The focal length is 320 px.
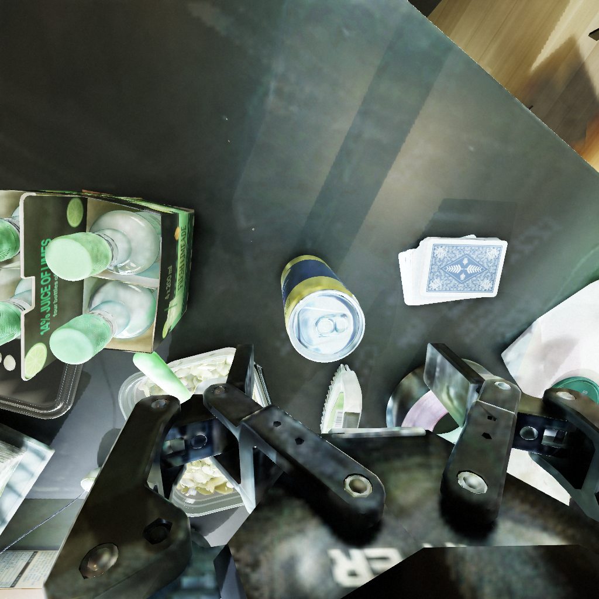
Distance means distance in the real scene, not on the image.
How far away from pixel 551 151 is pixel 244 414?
0.425m

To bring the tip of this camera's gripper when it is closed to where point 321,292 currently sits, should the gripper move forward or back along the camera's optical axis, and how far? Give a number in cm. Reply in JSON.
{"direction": "forward", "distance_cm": 4.8}

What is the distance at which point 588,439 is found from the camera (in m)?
0.104

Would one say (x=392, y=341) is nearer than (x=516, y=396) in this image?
No

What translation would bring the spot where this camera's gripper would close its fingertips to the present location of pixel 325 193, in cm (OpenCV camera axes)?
(0.8, -13.8, 16.8)

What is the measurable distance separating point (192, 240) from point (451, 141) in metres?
0.289

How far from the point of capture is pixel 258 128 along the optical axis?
317mm

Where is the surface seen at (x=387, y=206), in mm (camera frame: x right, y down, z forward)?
(95, -101, 349)

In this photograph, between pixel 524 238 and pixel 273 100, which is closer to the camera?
pixel 273 100

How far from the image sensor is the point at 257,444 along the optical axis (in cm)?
8.6

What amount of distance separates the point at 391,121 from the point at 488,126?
0.336 feet

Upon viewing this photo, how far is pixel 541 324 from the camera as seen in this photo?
1.327 ft

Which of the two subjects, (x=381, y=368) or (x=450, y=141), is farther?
(x=381, y=368)

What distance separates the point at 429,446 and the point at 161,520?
70mm

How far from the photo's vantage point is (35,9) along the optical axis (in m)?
0.277

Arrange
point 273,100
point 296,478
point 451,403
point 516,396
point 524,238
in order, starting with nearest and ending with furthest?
point 296,478 → point 516,396 → point 451,403 → point 273,100 → point 524,238

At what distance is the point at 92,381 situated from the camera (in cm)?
38.0

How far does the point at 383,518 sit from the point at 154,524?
1.88 inches

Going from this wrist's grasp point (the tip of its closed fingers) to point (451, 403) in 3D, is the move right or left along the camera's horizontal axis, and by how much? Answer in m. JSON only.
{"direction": "right", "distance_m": 0.045}

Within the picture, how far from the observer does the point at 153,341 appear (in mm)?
255

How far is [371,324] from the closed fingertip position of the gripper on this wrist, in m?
0.225

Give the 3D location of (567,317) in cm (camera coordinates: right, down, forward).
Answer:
(33.5, 2.3, 40.5)

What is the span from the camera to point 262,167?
327 millimetres

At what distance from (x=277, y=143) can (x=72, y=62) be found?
19.3 centimetres

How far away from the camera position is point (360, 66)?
12.16 inches

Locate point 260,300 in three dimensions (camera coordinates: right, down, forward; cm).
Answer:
(-4.5, 0.2, 36.8)

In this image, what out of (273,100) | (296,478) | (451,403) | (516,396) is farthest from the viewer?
(273,100)
